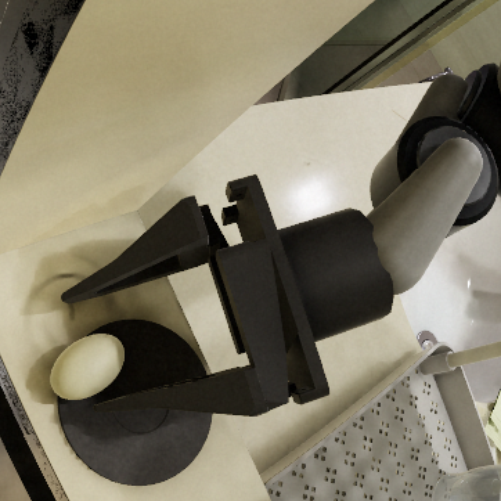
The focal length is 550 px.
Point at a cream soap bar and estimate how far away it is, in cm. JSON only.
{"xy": [92, 377], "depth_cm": 25.0}
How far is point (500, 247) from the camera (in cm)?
83.4
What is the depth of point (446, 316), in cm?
82.9
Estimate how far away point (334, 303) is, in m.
0.233
